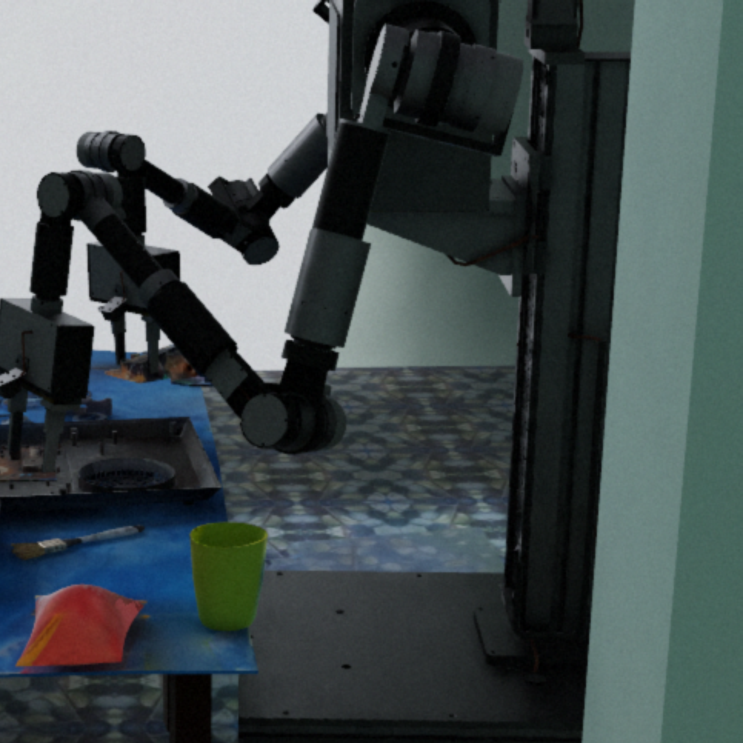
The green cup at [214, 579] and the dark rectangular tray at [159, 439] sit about 2ft from each other.
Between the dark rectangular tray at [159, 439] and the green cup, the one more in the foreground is the green cup.
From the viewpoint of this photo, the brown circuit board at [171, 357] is 9ft away.
